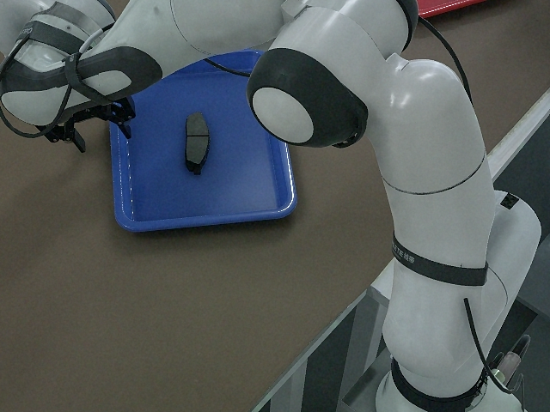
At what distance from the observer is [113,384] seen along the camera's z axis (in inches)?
52.42

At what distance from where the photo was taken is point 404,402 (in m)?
1.35

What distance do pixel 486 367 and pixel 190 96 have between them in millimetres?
723

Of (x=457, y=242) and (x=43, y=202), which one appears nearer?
(x=457, y=242)

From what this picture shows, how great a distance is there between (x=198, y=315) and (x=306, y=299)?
0.490 feet

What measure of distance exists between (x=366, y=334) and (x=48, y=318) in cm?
57.5

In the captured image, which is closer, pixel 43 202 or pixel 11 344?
pixel 11 344

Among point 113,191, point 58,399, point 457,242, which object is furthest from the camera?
point 113,191

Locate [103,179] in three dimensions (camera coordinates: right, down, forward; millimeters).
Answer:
(-255, -39, 1516)

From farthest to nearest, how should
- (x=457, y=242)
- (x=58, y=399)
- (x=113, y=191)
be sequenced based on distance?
(x=113, y=191) > (x=58, y=399) > (x=457, y=242)

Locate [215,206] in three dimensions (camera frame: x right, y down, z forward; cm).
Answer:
(-8.7, 0.1, 149.3)

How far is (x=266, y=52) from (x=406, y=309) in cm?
32.6

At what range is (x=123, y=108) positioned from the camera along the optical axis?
1443mm

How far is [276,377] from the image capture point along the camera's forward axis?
1.33m

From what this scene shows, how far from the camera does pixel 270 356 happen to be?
1.35 metres

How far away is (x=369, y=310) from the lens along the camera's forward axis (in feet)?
5.43

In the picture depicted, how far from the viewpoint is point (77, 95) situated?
115.1cm

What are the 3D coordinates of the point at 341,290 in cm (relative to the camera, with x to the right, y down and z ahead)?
(9.3, 11.8, 142.0)

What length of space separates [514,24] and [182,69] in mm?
568

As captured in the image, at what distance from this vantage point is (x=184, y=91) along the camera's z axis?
1.62 metres

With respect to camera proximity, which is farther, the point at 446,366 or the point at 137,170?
the point at 137,170

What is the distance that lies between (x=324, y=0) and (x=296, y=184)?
0.55 metres

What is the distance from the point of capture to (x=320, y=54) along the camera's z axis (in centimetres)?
95.2
